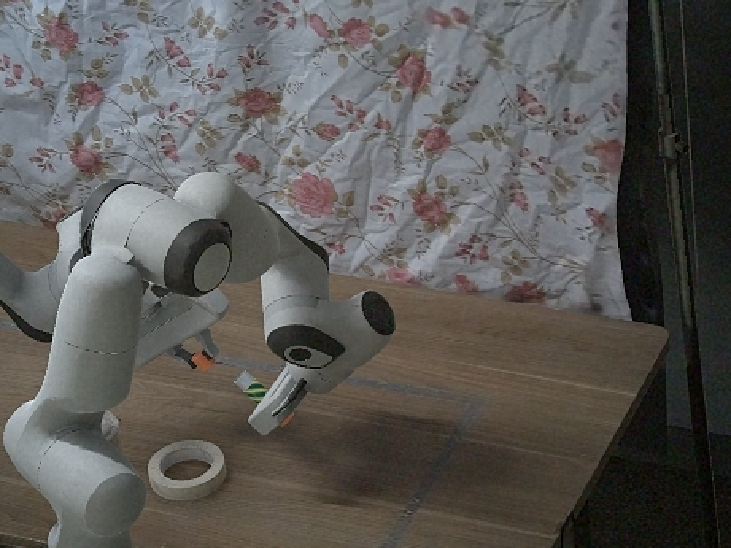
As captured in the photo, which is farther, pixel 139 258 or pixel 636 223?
pixel 636 223

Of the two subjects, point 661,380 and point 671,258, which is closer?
point 661,380

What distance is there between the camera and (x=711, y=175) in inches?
212.34

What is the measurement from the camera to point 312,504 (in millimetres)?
4459

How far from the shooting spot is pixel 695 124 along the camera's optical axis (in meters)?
5.34

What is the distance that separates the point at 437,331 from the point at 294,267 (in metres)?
0.53

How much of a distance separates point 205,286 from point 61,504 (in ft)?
1.13

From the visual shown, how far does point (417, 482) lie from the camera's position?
4475 mm

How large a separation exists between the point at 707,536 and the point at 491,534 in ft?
2.55

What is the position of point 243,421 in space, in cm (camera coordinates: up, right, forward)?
(-22.4, -18.4, 464.0)

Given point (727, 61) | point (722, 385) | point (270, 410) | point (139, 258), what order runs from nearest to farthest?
point (139, 258) < point (270, 410) < point (727, 61) < point (722, 385)

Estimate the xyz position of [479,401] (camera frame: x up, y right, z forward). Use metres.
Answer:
(-0.191, 0.171, 4.619)

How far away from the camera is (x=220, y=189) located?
4.01 metres

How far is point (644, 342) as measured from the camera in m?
4.70

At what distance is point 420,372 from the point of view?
15.402 ft

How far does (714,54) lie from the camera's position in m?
5.25

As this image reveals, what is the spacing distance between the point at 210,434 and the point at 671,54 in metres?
1.18
